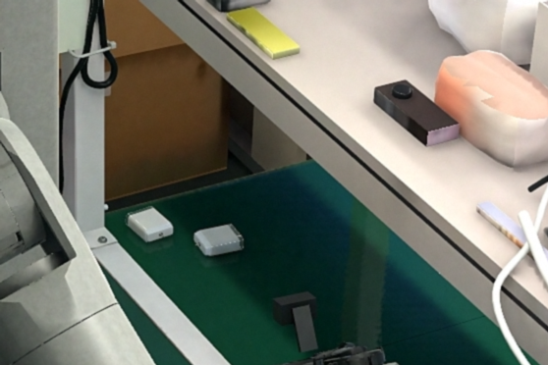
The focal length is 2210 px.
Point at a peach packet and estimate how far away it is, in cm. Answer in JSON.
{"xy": [475, 84], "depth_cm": 221.2}
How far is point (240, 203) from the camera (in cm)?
290.9
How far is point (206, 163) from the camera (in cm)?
434.9
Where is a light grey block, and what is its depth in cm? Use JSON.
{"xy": [214, 240], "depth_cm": 280.0}
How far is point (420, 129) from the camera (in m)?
2.226
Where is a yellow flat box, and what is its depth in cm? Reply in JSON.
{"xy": [270, 45], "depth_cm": 236.4}
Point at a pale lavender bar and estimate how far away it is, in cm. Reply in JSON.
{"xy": [497, 219], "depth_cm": 210.9}
